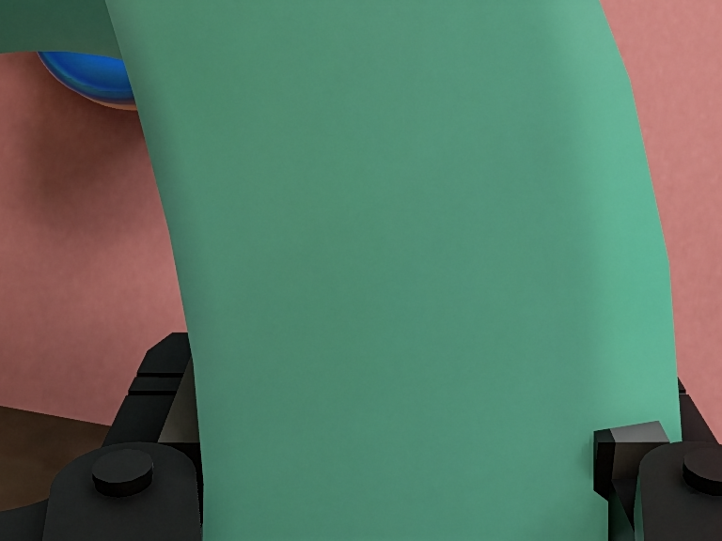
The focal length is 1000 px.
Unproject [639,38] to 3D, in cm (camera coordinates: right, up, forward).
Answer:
(8.7, 7.3, 31.2)

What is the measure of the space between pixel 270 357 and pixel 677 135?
0.255 meters

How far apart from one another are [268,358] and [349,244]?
12 millimetres

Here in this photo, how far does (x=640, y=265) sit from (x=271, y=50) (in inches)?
1.55

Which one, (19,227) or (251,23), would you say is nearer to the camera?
(251,23)

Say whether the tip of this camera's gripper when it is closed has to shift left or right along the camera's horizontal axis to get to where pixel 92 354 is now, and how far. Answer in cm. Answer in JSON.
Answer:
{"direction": "left", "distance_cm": 9.0}

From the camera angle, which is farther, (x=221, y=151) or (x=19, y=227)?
(x=19, y=227)

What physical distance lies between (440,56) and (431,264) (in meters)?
0.019

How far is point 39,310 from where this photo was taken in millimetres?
318

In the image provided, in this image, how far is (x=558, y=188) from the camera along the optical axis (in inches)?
3.60

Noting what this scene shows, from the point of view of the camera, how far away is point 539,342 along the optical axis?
0.299 feet

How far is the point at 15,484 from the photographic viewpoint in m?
0.399

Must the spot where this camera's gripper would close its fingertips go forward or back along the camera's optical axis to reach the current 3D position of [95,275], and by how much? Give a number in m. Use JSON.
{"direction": "forward", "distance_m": 0.193}

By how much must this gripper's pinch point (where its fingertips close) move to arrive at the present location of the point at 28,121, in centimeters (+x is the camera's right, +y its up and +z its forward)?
(-11.1, 6.1, 19.4)

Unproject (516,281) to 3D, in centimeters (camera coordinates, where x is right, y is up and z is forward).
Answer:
(1.4, -0.1, 9.1)

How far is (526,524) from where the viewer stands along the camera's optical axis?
0.301ft

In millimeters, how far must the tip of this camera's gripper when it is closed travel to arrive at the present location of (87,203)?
217

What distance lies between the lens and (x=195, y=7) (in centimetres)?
8.6

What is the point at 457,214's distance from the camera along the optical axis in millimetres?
89

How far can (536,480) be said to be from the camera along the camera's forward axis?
92mm

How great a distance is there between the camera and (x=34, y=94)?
31.8 cm

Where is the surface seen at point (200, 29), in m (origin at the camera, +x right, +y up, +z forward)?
(-0.014, 0.021, 0.086)
